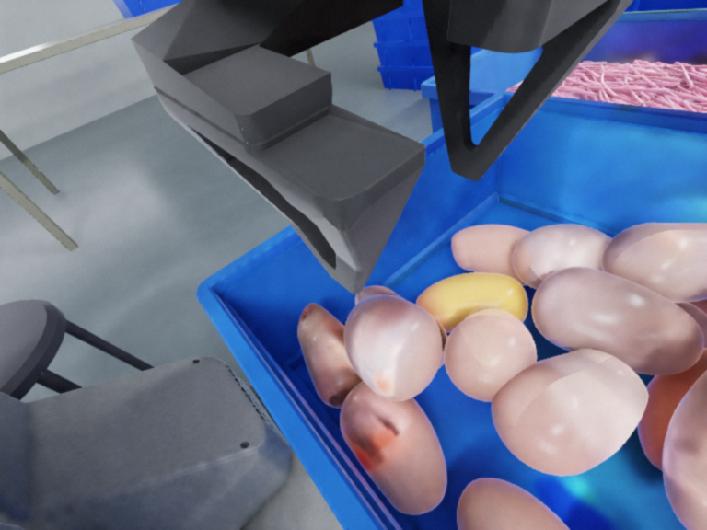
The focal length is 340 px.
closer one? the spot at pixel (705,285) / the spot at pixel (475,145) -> the spot at pixel (475,145)
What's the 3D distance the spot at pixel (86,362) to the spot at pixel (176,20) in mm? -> 1391 mm
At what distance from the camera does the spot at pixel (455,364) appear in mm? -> 256 mm
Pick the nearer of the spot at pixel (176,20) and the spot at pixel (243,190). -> the spot at pixel (176,20)
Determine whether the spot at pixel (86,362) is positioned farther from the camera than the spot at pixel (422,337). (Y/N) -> Y
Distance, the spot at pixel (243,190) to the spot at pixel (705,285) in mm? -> 1739 mm
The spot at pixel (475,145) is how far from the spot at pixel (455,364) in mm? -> 168 mm
